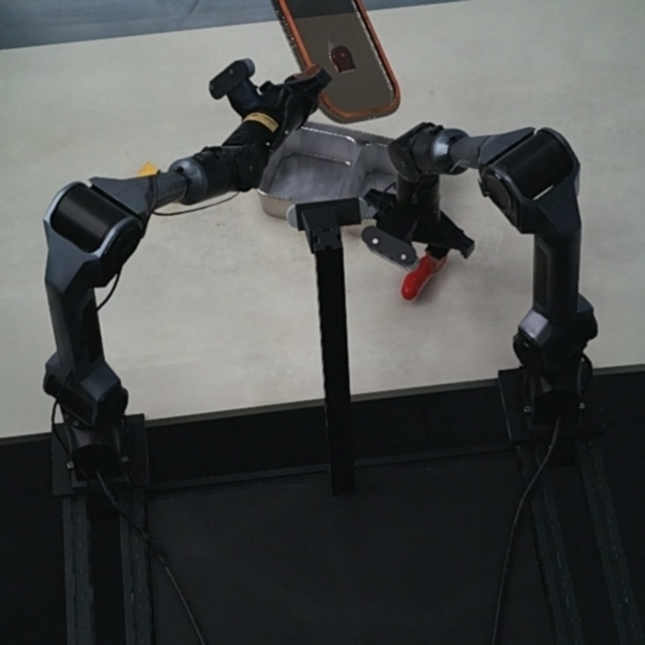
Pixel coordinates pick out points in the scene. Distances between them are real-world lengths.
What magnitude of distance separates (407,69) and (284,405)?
0.625m

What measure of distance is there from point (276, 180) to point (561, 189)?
67.9 centimetres

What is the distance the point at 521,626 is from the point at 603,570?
126 mm

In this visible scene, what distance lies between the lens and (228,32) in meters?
2.865

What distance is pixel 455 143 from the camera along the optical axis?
7.305 feet

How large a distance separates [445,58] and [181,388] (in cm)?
70.1

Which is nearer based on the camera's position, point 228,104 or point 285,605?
point 285,605

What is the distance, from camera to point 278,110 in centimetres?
234.5

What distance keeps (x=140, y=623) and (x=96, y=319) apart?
0.392m

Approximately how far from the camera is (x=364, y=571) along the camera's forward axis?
2.331 meters

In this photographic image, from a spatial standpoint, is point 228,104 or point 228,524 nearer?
point 228,524

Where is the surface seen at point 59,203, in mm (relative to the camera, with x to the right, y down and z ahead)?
(-297, -135, 2095)

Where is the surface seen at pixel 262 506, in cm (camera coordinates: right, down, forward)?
(-7.8, 23.8, 239.2)

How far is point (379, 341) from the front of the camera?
8.253ft

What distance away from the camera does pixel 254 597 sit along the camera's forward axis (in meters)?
2.317

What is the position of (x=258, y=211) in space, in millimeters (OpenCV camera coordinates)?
(-92, -160, 2656)

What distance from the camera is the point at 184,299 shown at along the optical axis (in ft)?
8.428

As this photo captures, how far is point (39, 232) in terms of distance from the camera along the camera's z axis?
2.649 m

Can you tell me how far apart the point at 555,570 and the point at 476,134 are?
721 millimetres

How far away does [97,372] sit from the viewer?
2.249m

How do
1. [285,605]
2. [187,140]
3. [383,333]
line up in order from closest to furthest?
[285,605]
[383,333]
[187,140]

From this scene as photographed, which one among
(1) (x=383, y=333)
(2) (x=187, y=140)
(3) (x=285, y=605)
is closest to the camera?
(3) (x=285, y=605)

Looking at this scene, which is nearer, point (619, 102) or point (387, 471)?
point (387, 471)
